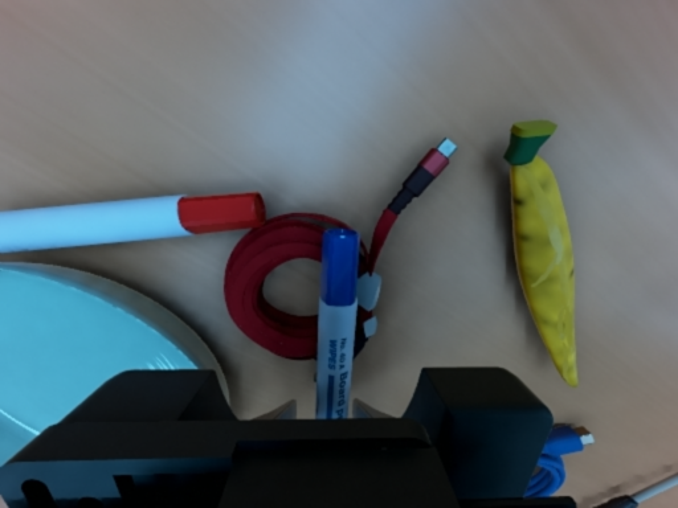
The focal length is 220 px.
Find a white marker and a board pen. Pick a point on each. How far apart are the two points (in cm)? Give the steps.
White marker: at (119, 217), depth ≈ 9.3 cm
Board pen: at (338, 353), depth ≈ 10.4 cm
Gap across the image ≈ 10.9 cm
Depth gap = 10.4 − 9.3 = 1.1 cm
Total distance = √(gap across the image² + depth gap²) = √(10.9² + 1.1²) = 11.0 cm
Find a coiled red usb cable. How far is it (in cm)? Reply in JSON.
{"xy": [250, 263], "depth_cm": 10.9}
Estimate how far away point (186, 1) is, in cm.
8.2
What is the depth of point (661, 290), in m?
0.132
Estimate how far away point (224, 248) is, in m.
0.118
